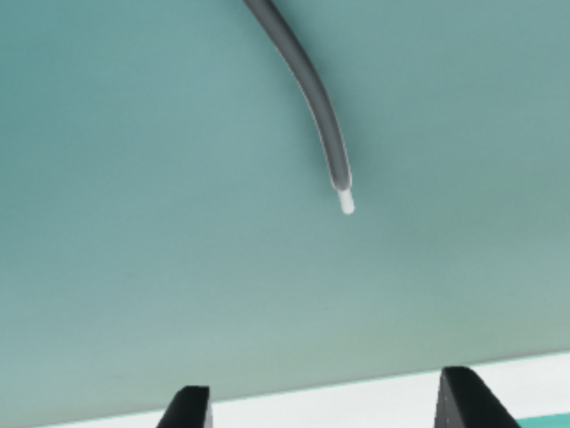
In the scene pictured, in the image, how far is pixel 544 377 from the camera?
23.8 cm

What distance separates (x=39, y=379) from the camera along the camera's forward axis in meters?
0.242

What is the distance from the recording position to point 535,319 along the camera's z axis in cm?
21.1

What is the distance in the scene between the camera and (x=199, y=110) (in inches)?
6.04

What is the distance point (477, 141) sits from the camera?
0.159 meters

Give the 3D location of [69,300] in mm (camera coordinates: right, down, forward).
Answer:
(-45, 18, 207)

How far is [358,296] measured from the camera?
0.204 m

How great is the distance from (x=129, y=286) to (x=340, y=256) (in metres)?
0.044

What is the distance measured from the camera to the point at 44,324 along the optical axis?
21.7 cm

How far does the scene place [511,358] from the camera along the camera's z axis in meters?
0.227

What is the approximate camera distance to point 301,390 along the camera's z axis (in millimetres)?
245

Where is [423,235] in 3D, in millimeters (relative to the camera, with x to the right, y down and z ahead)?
(26, 4, 183)

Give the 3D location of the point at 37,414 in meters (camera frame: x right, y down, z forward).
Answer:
(-0.065, 0.053, 0.262)
